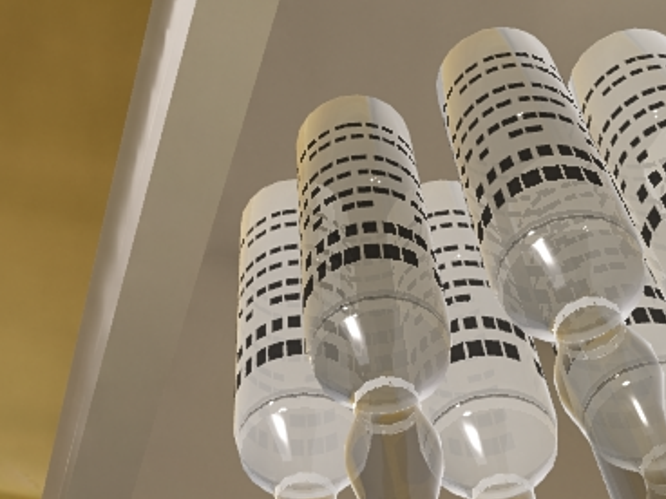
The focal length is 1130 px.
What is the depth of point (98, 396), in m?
0.051
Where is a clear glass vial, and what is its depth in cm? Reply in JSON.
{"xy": [395, 340], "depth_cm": 12.8}
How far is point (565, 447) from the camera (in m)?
0.174
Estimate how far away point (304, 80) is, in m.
0.172
